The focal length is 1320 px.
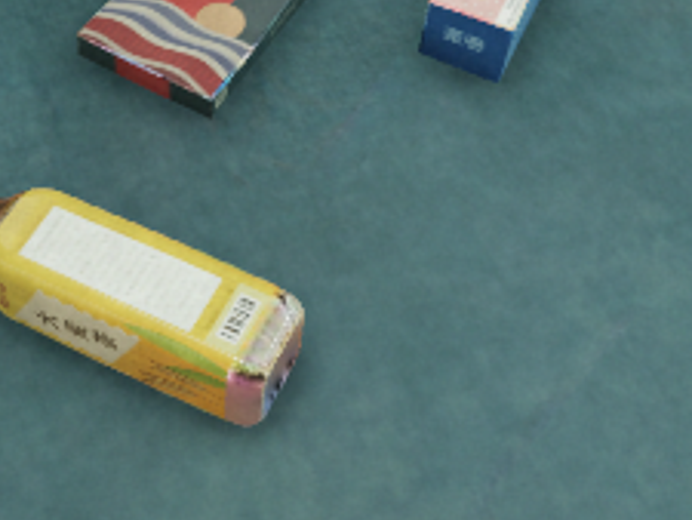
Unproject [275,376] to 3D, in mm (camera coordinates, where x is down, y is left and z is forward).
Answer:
(58, 36, 660)

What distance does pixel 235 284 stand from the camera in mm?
638

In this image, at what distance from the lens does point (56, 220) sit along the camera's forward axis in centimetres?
65.0

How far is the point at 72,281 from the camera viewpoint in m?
0.63

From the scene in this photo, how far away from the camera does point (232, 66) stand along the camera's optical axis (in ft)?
2.52

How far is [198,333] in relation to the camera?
24.43 inches

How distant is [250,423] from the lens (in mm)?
648

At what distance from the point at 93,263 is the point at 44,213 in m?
0.04

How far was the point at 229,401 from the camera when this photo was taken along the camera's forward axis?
63.5 cm

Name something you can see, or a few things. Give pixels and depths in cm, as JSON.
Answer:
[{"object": "yellow tea bottle", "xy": [47, 235], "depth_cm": 64.4}]

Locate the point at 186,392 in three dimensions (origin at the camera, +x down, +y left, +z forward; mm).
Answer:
(65, 79, 647)

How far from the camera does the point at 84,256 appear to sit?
25.15 inches
